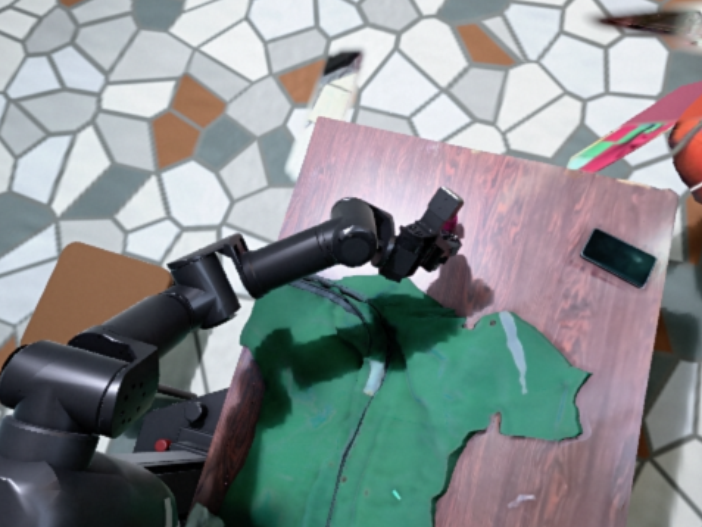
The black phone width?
It's about 0.08 meters across.

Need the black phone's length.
0.15 meters, roughly.

